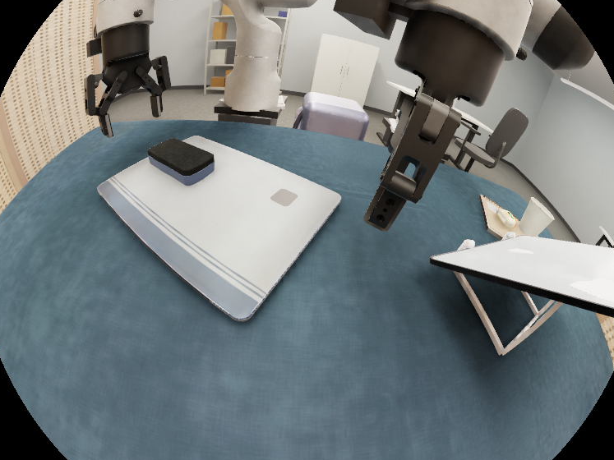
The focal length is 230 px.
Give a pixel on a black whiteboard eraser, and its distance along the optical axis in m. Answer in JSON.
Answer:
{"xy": [176, 161], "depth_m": 0.261}

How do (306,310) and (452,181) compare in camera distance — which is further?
(452,181)

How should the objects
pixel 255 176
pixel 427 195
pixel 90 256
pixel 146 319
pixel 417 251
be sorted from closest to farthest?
pixel 146 319, pixel 90 256, pixel 417 251, pixel 255 176, pixel 427 195

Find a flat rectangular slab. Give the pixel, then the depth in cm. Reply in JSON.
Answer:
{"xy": [260, 209], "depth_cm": 25.8}

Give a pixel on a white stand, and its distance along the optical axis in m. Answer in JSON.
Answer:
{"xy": [512, 343], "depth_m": 0.161}

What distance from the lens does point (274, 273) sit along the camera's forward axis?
203 millimetres

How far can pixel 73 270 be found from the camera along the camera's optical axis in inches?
6.27

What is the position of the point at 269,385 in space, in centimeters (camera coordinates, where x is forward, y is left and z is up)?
(14.4, 2.8, -11.6)

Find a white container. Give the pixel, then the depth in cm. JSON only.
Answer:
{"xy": [533, 214], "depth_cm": 33.3}

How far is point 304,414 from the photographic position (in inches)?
5.20

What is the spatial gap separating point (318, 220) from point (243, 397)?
0.194 meters

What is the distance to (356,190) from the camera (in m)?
0.347

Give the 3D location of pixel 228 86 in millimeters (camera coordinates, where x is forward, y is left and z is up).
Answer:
(494, 202, 368)

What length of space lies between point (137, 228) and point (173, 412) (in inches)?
7.26

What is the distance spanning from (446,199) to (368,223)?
321 mm

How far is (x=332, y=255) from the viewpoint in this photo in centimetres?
24.8

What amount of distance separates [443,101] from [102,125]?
0.399 m

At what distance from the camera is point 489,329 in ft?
0.642

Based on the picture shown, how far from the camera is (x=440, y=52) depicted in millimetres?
92

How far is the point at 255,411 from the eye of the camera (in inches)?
5.03

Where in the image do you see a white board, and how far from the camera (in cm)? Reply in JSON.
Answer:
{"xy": [550, 263], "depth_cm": 13.5}
